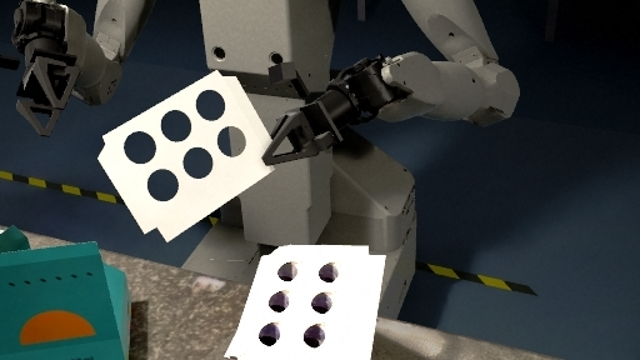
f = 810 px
Prompt: will need to grip the white holed insert @ [189, 206], how wide is it
Answer in meters.
Response: Around 0.224 metres, I'd say.

Prompt: The white holed insert @ [189, 206] — depth, in meters?
Response: The white holed insert @ [189, 206] sits about 1.087 metres away.

